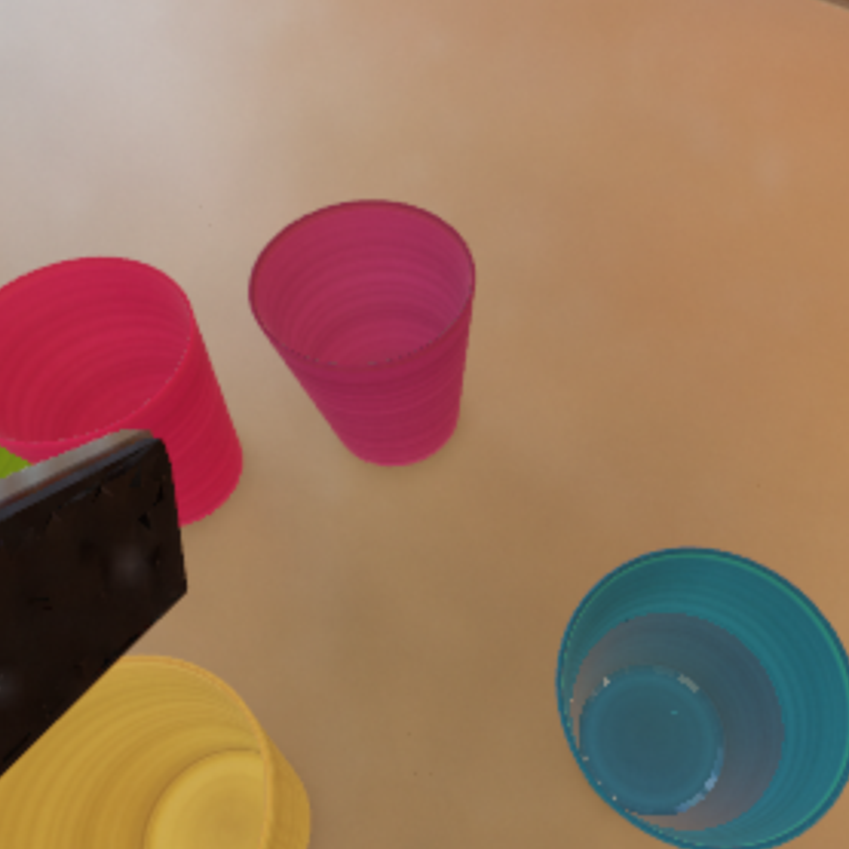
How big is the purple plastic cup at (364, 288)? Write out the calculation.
Real size ≈ 9.3 cm
Edges: (310, 211), (458, 419)
Size in the image = √((458 - 310)² + (419 - 211)²) = 255 px
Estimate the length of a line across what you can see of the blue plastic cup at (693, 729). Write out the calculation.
Real size ≈ 8.0 cm
Edges: (643, 830), (773, 570)
Size in the image = √((773 - 643)² + (830 - 570)²) = 291 px
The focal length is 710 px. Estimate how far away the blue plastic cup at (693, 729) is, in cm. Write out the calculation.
Distance = focal length × real size / size in the image = 710 × 8.0 / 291 = 19.5 cm
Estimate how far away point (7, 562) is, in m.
0.06
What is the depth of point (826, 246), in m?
0.36
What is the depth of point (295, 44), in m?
0.43
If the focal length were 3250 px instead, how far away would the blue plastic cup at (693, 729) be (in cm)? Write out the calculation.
Distance = focal length × real size / size in the image = 3250 × 8.0 / 291 = 89.3 cm
